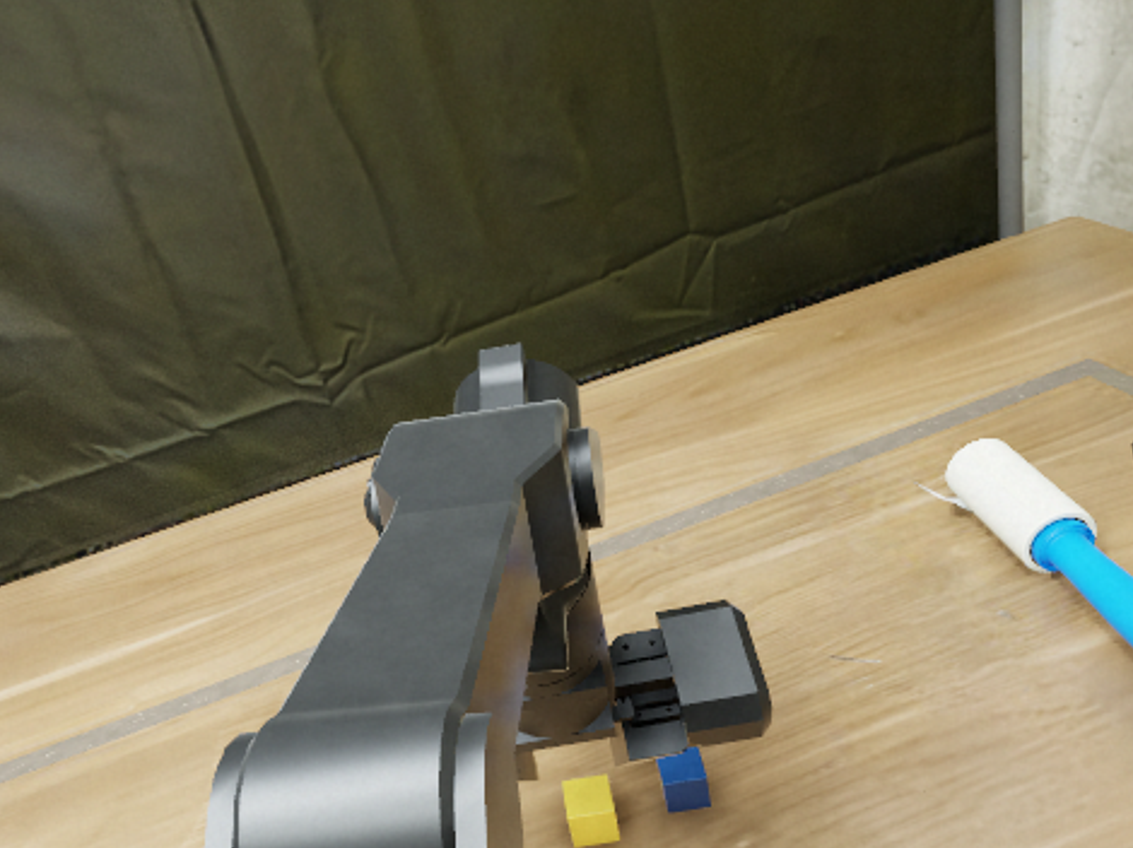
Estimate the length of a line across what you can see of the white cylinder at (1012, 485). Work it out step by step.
Physical size ≈ 5.0 cm
Opposite edges: (983, 520), (1030, 465)
Apparent size = √((1030 − 983)² + (520 − 465)²) = 72 px
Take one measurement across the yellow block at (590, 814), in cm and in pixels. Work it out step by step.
Physical size ≈ 3.6 cm
Opposite edges: (584, 778), (596, 842)
Apparent size = √((596 − 584)² + (842 − 778)²) = 65 px
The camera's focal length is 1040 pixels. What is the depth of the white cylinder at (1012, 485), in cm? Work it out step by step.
Distance = focal length × physical size / apparent size = 1040 × 5.0 / 72 = 72.2 cm
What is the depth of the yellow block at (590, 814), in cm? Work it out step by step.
Distance = focal length × physical size / apparent size = 1040 × 3.6 / 65 = 57.6 cm
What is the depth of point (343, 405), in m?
1.04
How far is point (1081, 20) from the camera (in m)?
1.04
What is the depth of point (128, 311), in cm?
93.7
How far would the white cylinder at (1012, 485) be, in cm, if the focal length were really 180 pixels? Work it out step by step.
Distance = focal length × physical size / apparent size = 180 × 5.0 / 72 = 12.5 cm
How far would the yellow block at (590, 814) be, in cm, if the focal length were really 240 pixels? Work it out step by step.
Distance = focal length × physical size / apparent size = 240 × 3.6 / 65 = 13.3 cm
